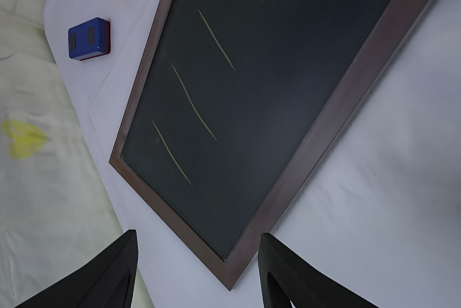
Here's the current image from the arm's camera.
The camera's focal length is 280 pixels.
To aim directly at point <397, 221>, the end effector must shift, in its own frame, down.
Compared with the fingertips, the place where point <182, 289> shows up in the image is lower.
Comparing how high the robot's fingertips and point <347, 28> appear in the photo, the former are lower.
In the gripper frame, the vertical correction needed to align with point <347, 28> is 70 mm up.
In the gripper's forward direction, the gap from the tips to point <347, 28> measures 191 mm.
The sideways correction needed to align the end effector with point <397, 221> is 171 mm to the right.
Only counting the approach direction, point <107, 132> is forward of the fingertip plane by 396 mm.
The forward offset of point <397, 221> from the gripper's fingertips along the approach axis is 105 mm.
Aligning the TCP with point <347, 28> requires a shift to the right.
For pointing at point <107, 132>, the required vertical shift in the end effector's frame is down.
